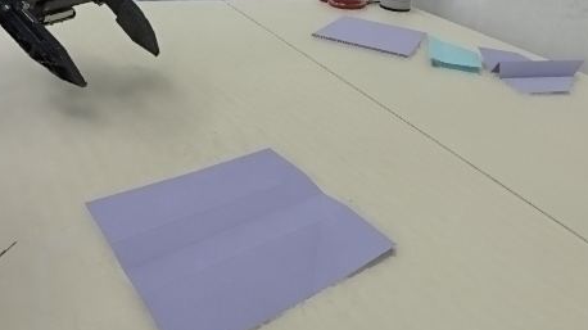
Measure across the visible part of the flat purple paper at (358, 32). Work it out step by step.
Physical size ≈ 14.6 cm
Opposite edges: (326, 25), (417, 45)
Size in pixels = sqrt((417 - 326)^2 + (45 - 25)^2) = 93 px
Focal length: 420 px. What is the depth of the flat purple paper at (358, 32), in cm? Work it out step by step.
Depth = focal length * physical size / size in pixels = 420 * 14.6 / 93 = 65.9 cm
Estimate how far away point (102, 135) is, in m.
0.351
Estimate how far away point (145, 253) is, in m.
0.249
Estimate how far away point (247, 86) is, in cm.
46.1
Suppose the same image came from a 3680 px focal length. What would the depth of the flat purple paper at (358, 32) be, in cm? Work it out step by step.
Depth = focal length * physical size / size in pixels = 3680 * 14.6 / 93 = 577.7 cm
